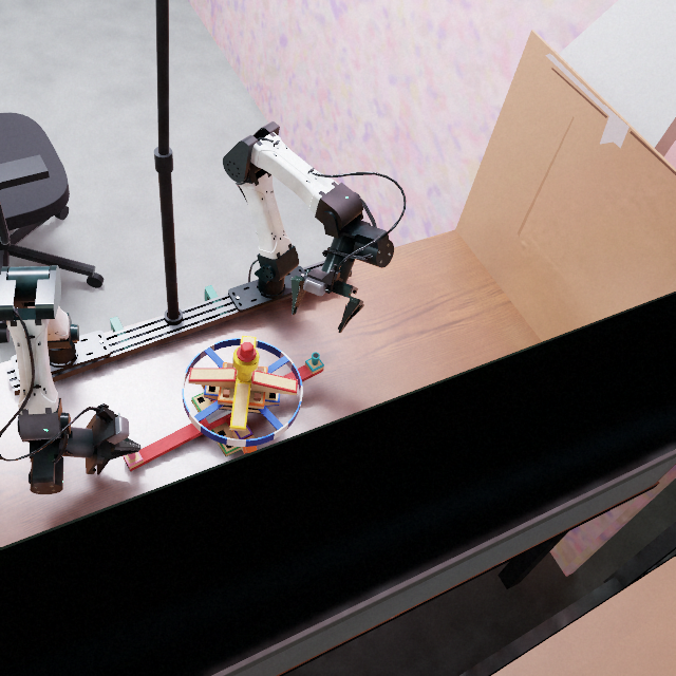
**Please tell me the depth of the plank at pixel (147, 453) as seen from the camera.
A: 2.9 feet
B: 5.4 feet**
B

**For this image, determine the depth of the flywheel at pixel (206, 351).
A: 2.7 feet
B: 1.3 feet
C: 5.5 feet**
C

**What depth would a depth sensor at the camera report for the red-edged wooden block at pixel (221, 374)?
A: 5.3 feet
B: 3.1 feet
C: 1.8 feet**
A

